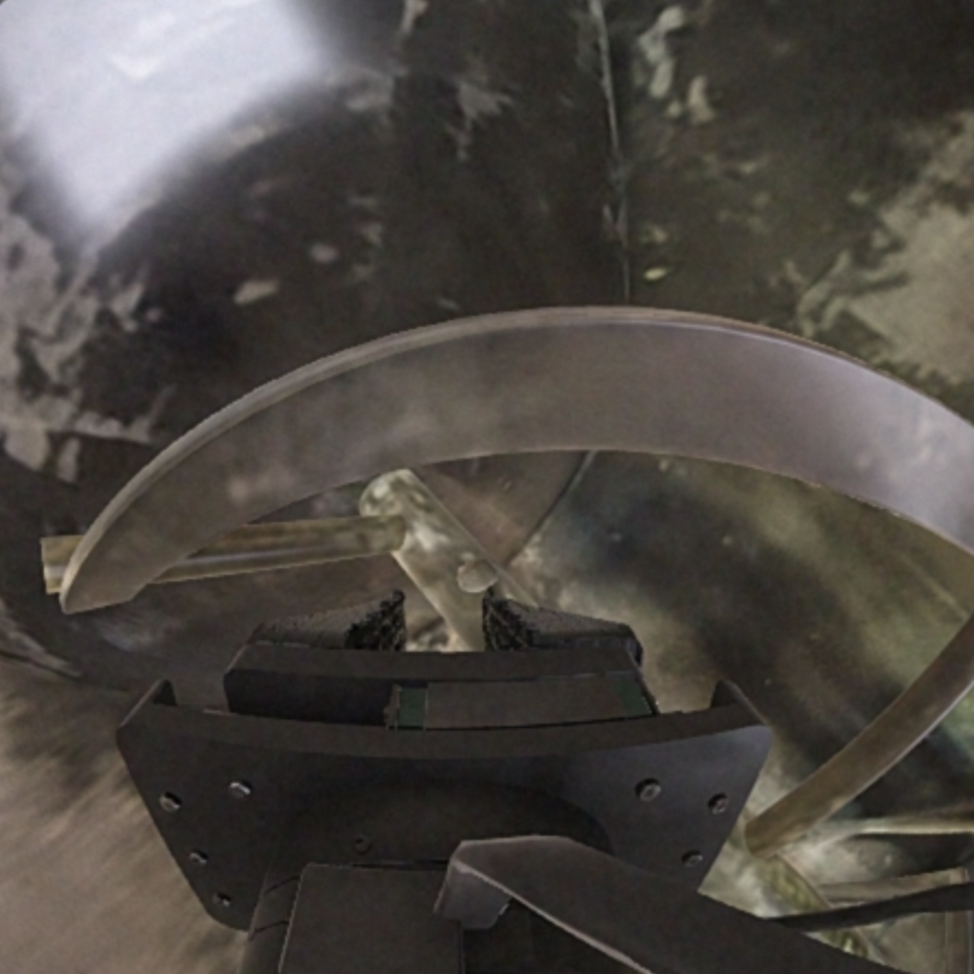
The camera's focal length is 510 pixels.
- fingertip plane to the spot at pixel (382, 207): 21 mm.
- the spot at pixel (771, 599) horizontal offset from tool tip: Right by 209 mm.
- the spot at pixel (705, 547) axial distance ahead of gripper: 142 mm.
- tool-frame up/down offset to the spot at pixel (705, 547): Down by 36 mm.
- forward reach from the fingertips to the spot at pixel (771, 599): 102 mm.
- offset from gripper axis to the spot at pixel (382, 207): Left by 21 mm, up by 134 mm.
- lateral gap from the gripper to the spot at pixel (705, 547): Right by 173 mm.
